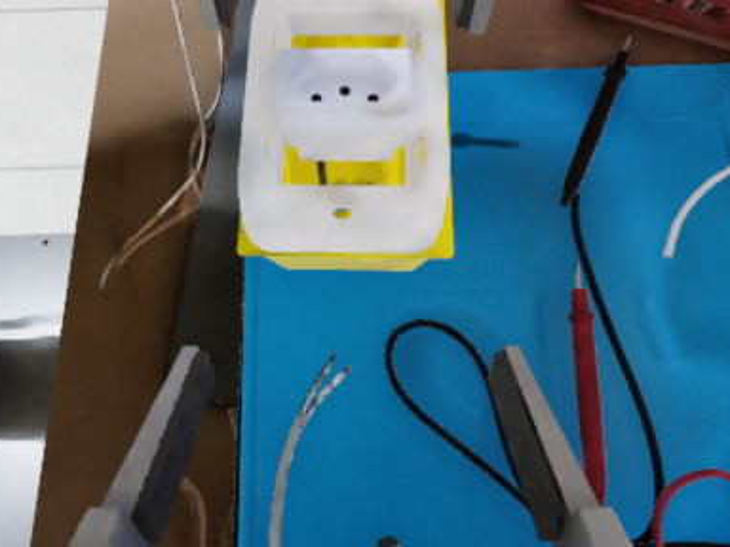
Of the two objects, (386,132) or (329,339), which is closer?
(386,132)

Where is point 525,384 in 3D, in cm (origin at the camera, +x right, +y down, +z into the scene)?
(4.2, 2.9, 11.1)

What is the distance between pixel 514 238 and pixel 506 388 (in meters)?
0.091

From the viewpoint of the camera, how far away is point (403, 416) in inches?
6.59

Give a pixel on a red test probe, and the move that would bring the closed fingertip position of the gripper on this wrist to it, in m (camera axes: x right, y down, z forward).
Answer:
[582, 377], offset (0.087, 0.013, 0.041)

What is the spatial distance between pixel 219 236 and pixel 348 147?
16.2cm

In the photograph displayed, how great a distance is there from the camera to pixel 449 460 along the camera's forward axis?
164 mm

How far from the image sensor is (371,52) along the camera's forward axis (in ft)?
0.443

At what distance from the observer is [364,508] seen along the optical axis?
0.523ft

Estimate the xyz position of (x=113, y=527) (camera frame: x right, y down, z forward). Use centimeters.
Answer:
(-4.7, 4.7, 7.7)

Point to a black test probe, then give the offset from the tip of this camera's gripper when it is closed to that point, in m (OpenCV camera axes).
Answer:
[594,126], offset (0.105, -0.091, 0.065)

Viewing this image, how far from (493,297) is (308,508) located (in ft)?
0.365

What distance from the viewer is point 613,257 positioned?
0.184 meters

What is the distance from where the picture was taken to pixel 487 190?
0.191 m

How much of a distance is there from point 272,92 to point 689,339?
0.189 m

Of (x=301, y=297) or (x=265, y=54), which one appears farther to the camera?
(x=301, y=297)

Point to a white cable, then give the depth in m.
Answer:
(282, 470), 0.158 m

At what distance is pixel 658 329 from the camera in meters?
0.177

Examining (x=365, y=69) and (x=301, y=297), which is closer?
(x=365, y=69)

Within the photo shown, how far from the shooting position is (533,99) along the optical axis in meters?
0.201
